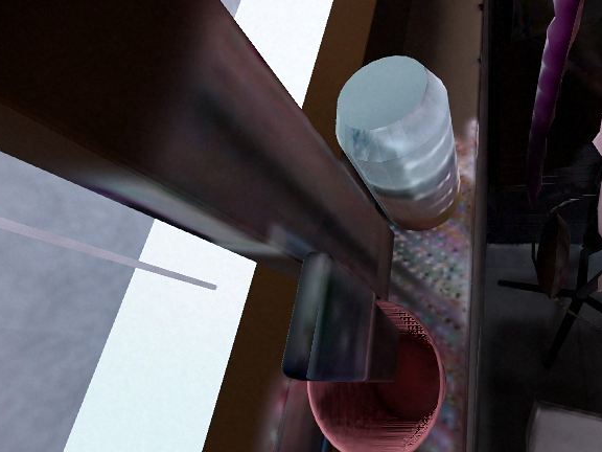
Looking at this photo, would you say pixel [542, 127] is nearer to the camera than pixel [407, 125]?
A) Yes
B) No
B)
Looking at this photo, would you say the plastic bottle at [406, 161] is nearer to the camera than pixel [325, 308]?
A) Yes
B) No
B)
Looking at this photo, would you say pixel [437, 204] is nearer to the camera than pixel [392, 129]?
A) No
B) Yes
A)
